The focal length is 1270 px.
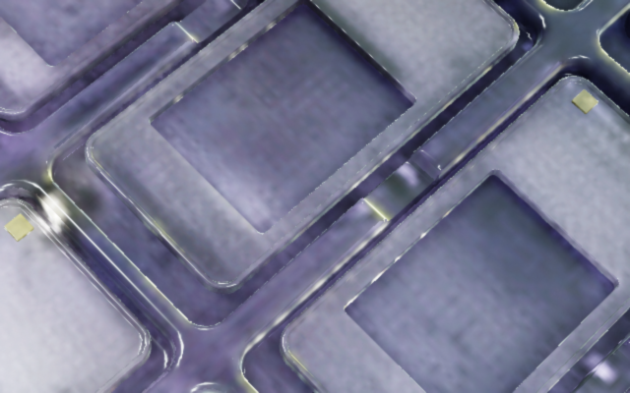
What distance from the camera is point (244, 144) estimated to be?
1.033 ft

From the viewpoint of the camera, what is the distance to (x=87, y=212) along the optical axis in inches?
11.96

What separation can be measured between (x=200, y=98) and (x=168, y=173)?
24 mm

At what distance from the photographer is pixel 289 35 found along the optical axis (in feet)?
1.078

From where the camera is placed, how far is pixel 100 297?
0.958 feet

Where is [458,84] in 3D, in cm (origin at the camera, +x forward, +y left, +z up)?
(32.3, -3.6, 2.8)

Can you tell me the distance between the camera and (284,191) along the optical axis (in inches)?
12.24

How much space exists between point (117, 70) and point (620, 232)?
0.129m

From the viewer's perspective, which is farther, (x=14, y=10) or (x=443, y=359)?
(x=14, y=10)

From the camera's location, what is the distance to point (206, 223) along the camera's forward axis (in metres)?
0.302

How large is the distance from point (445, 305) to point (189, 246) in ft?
0.204

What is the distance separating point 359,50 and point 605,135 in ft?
0.216

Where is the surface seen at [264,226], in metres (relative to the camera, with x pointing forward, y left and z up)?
(0.307, 0.012, -0.007)

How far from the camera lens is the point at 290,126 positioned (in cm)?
31.8

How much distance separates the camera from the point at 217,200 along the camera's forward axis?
0.304 m

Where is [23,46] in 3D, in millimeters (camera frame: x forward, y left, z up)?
(316, 72, 37)

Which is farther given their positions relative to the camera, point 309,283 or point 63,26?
point 63,26

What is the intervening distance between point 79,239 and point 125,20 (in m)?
0.061

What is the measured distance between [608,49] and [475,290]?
7.9 cm

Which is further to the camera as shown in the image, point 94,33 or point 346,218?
point 94,33

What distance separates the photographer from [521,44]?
1.095ft
